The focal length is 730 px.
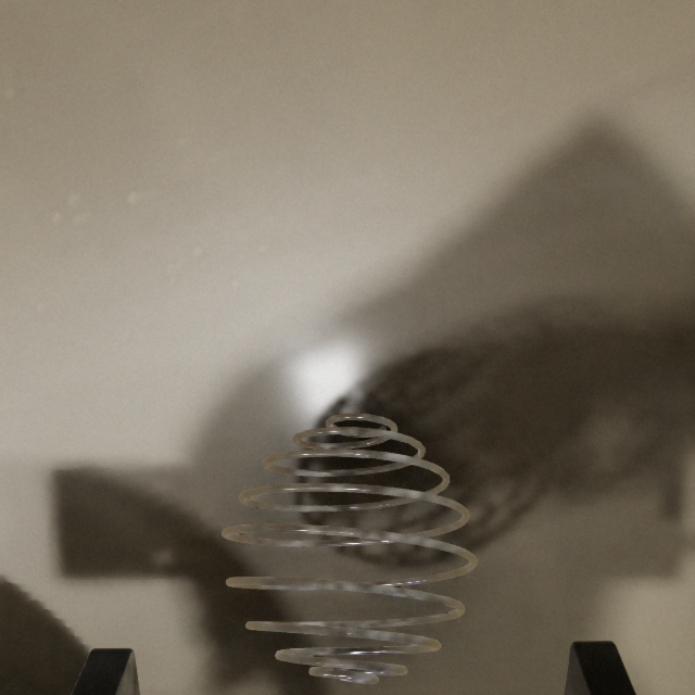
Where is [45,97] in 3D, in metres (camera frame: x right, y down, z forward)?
(-0.068, -0.057, 0.165)

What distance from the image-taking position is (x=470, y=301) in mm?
172

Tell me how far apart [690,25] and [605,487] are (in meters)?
0.11

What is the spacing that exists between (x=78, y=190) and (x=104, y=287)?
0.02m

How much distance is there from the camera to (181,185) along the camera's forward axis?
0.551ft

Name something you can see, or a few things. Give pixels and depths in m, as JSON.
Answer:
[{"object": "wire ball", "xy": [330, 628], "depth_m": 0.129}]

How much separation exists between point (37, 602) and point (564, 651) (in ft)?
0.44

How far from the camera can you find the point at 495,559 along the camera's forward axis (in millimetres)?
182

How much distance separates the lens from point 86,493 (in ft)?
0.59

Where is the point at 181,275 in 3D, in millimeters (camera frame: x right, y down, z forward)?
(-39, -17, 171)

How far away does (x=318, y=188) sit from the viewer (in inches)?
6.62

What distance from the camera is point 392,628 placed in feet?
0.61

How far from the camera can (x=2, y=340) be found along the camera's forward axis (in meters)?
0.17

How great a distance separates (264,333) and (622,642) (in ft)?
0.39

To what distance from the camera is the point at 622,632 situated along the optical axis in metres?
0.18
